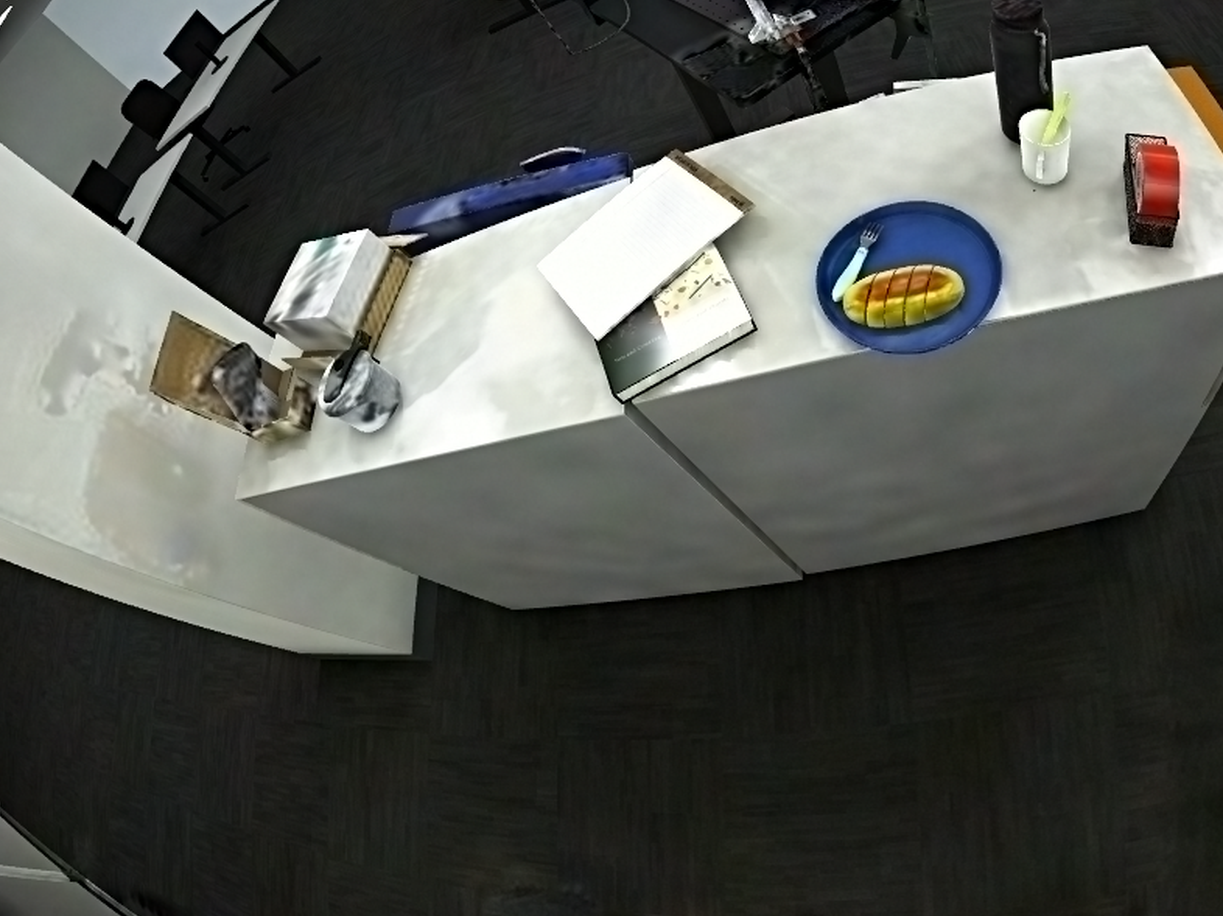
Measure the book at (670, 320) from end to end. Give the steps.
Actual span ≈ 21.3 cm
Edges: (600, 359), (735, 285)
Apparent span = √((735 - 600)² + (359 - 285)²) = 154 px
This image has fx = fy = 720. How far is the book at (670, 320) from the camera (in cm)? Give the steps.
Distance from the camera = focal length · actual span / apparent span = 720 · 21.3 / 154 = 99.6 cm
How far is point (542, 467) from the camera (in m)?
1.139
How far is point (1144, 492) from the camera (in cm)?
143.8
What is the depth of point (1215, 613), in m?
1.378
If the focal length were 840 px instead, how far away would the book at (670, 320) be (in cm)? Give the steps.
Distance from the camera = focal length · actual span / apparent span = 840 · 21.3 / 154 = 116.2 cm
